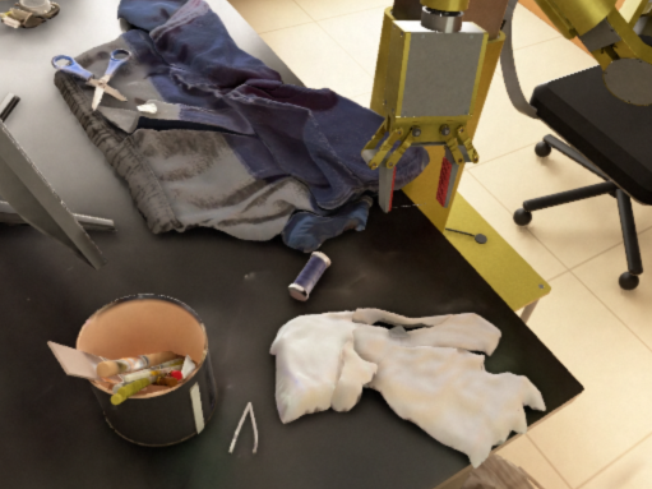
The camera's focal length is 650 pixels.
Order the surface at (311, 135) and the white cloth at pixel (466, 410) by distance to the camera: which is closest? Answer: That would be the white cloth at pixel (466, 410).
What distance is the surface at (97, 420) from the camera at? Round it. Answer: Close to 23 in.
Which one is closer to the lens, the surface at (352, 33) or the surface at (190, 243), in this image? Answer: Closer: the surface at (190, 243)
